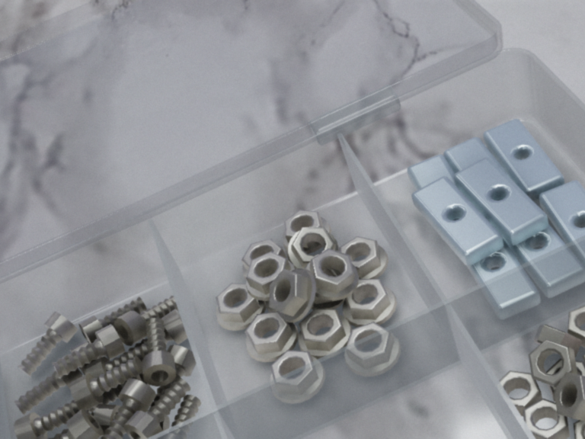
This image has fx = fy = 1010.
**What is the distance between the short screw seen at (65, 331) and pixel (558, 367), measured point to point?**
Approx. 11.5 cm.

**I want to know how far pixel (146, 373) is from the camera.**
Approx. 21.6 cm.

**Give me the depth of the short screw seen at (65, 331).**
Approx. 24.0 cm.

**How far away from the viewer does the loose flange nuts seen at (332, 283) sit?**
Approx. 21.9 cm.

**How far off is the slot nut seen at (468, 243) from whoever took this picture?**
Approx. 21.8 cm.

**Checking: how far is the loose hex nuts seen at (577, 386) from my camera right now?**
Approx. 18.4 cm.

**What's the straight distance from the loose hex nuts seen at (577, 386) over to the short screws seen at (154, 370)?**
Approx. 8.7 cm.

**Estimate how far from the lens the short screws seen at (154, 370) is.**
Approx. 21.5 cm.

